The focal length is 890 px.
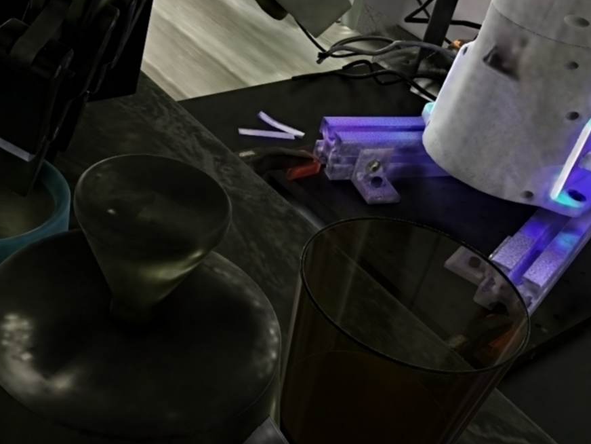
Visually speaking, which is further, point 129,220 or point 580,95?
point 580,95

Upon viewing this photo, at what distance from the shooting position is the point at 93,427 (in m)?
0.216

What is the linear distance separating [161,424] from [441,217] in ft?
2.107

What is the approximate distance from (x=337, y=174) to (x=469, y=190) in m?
0.140

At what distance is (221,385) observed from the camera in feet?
0.775

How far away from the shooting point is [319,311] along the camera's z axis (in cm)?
38.3

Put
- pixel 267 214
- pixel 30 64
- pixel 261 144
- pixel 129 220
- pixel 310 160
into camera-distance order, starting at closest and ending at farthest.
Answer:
pixel 129 220
pixel 30 64
pixel 267 214
pixel 310 160
pixel 261 144

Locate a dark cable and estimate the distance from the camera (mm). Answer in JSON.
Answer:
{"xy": [420, 88], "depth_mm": 979}

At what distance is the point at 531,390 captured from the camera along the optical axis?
69.6 cm

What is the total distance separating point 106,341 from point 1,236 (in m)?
0.238

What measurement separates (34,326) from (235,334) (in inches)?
2.19

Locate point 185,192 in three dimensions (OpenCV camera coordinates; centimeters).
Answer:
(-2.9, -0.8, 23.1)

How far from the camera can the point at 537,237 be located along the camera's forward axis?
30.00 inches

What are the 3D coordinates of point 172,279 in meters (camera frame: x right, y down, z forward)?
(-0.032, 0.015, 0.228)

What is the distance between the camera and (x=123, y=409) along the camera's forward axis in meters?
0.222

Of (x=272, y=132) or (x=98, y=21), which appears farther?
(x=272, y=132)

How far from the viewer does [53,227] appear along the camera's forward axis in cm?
38.9

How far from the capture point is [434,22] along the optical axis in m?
1.091
